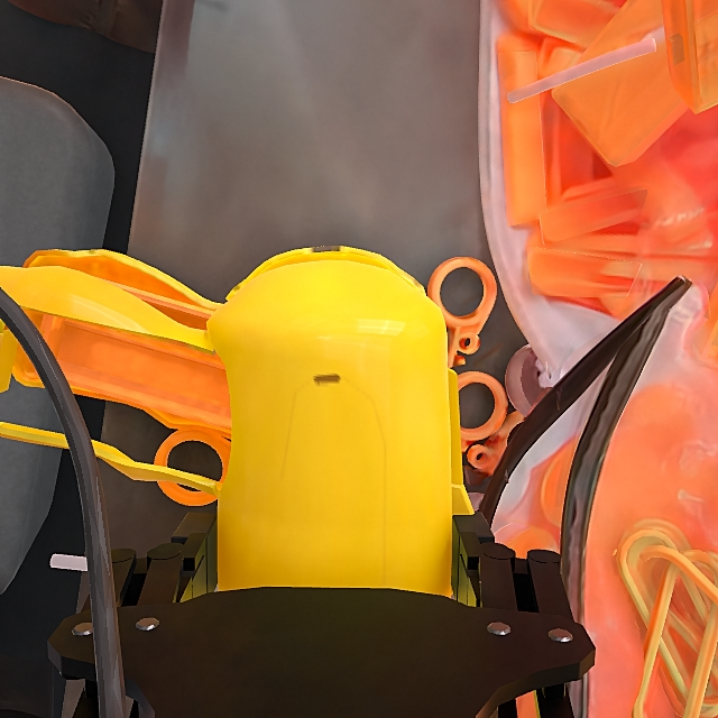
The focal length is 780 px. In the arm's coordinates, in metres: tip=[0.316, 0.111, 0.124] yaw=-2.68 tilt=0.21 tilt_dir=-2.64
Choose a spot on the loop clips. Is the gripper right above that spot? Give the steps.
Loop clips: at (669, 600)
Where the gripper would land: (318, 505)
Error right in the image ~ 0.094 m
Error up in the image ~ -0.022 m
Image right, in the arm's axes = (cos(yaw), sin(yaw)) = (cos(-2.68), sin(-2.68)) = (-0.895, -0.445)
Image up, in the arm's axes = (-sin(yaw), cos(yaw)) = (0.445, -0.895)
Move = error right * image right + error up * image up = 0.094 * (-0.895, -0.445) + (-0.022) * (0.445, -0.895) = (-0.094, -0.022) m
New position = tip + move = (0.316, 0.111) + (-0.094, -0.022) = (0.222, 0.089) m
Length of the move = sqrt((-0.094)**2 + (-0.022)**2) = 0.097 m
Lined up (within 0.02 m)? 0.097 >= 0.02, so no
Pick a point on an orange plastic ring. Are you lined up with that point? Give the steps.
Orange plastic ring: at (466, 322)
Where the gripper would land: (318, 505)
Error right in the image ~ 0.056 m
Error up in the image ~ 0.050 m
Image right, in the arm's axes = (cos(yaw), sin(yaw)) = (cos(-2.68), sin(-2.68)) = (-0.895, -0.445)
Image up, in the arm's axes = (-sin(yaw), cos(yaw)) = (0.445, -0.895)
Move = error right * image right + error up * image up = 0.056 * (-0.895, -0.445) + 0.050 * (0.445, -0.895) = (-0.028, -0.070) m
New position = tip + move = (0.316, 0.111) + (-0.028, -0.070) = (0.288, 0.041) m
Length of the move = sqrt((-0.028)**2 + (-0.070)**2) = 0.075 m
Lined up (within 0.02 m)? 0.075 >= 0.02, so no
